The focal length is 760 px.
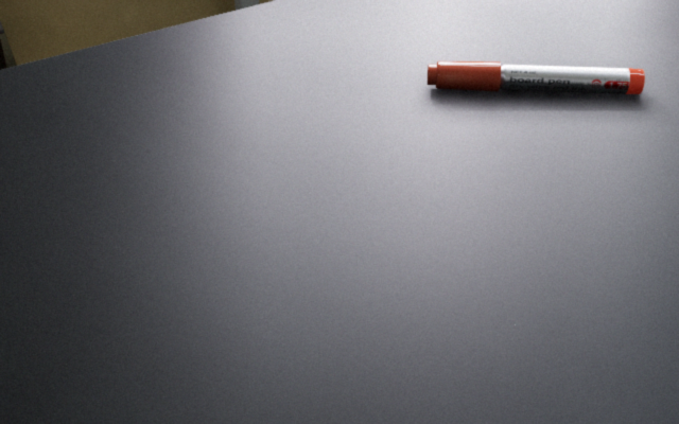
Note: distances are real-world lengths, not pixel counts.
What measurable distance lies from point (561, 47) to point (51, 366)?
15.90 inches

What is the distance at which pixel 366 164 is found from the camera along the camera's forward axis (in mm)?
446

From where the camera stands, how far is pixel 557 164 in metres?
0.440

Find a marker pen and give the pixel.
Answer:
(561, 82)

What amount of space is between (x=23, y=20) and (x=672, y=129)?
1.335 meters

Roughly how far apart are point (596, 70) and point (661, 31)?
0.367 feet

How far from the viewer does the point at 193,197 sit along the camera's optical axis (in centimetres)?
42.7

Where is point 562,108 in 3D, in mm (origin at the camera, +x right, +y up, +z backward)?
(143, 66, -485)

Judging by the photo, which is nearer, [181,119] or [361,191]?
[361,191]

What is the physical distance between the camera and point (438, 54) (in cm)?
54.5

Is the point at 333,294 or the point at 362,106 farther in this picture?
the point at 362,106

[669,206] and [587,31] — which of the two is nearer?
[669,206]

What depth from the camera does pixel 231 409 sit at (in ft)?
1.041

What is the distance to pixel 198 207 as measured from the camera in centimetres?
42.1

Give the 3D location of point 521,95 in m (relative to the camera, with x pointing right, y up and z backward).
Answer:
(0.120, 0.077, -0.499)

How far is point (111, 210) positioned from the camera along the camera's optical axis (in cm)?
42.1

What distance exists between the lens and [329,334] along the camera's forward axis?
1.139 feet

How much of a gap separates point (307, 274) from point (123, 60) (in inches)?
10.47
